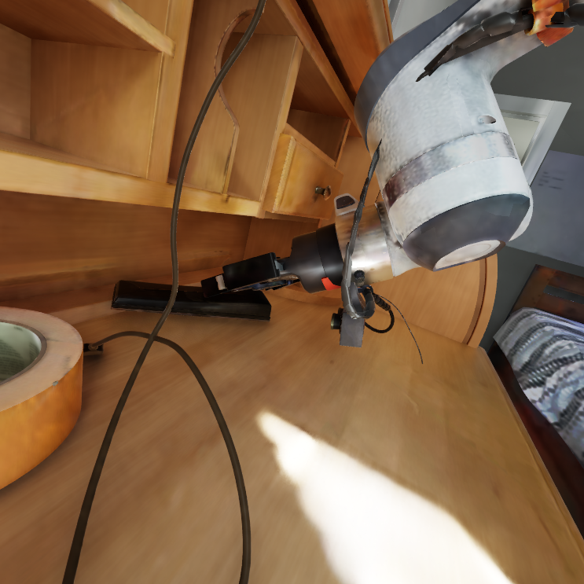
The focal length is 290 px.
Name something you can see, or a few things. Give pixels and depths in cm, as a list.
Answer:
- black keyboard cable [86, 512]: 10.9 cm
- wooden drawer [294, 164]: 32.2 cm

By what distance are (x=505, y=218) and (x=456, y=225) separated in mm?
31

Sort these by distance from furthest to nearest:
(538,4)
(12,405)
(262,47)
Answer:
(262,47)
(538,4)
(12,405)

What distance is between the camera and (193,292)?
364 mm

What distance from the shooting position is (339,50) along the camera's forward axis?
0.333 metres

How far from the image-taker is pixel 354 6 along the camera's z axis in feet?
0.847

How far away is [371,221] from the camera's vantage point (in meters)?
0.293

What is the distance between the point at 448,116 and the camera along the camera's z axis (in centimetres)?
19.1

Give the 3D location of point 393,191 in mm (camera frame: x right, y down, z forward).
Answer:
(78, -78, 220)

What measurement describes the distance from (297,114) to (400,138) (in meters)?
0.354

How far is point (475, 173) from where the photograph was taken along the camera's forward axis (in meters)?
0.182

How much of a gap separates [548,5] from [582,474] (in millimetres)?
1663

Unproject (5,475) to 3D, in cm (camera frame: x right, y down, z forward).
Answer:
(-14.1, 9.1, 14.3)

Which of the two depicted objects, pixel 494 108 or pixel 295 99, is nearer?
pixel 494 108

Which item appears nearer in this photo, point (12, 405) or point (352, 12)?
point (12, 405)

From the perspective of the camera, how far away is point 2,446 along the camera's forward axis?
13.6 centimetres

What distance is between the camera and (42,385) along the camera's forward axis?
0.489 ft

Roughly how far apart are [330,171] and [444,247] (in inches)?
10.65
